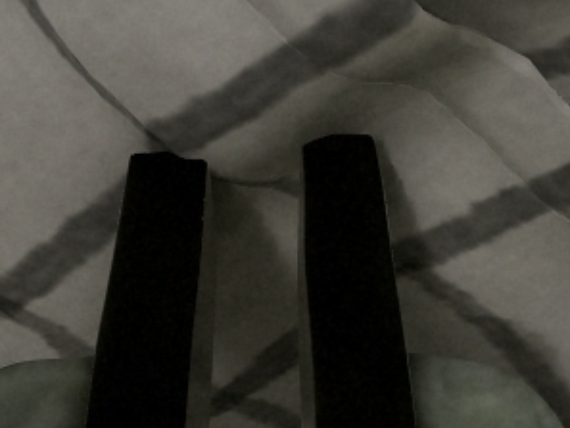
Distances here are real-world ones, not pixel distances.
The distance from pixel [334, 202] to pixel [507, 87] is 2.0 cm.
The straight-line distance between pixel [194, 119] and pixel [507, 114] is 3.0 cm.
In this image, the depth of pixel [194, 119] is roughly 9.3 cm.
Pixel [538, 29] is at a depth of 9.5 cm.
From where the picture was taken, pixel [507, 87] is about 9.8 cm away.
